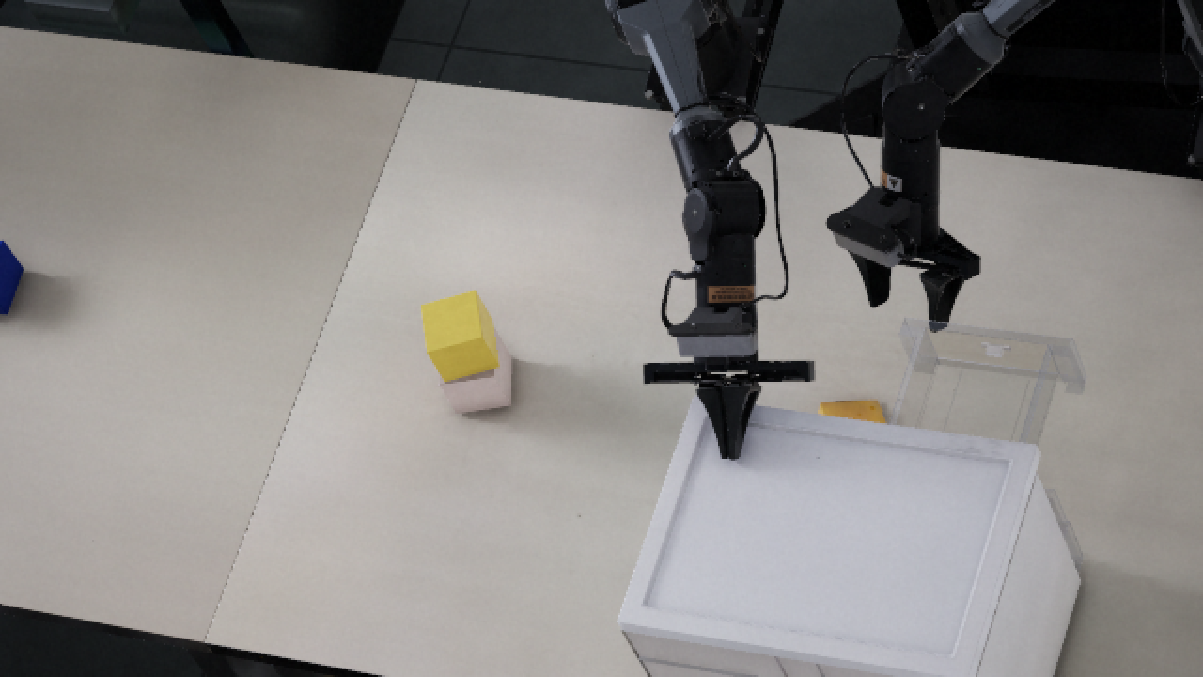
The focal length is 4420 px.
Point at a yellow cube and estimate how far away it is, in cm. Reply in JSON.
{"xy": [470, 326], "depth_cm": 448.6}
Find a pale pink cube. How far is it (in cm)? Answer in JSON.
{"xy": [487, 392], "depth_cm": 454.5}
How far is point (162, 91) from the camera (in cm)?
491.5
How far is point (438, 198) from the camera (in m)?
4.73
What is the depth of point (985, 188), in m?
4.54
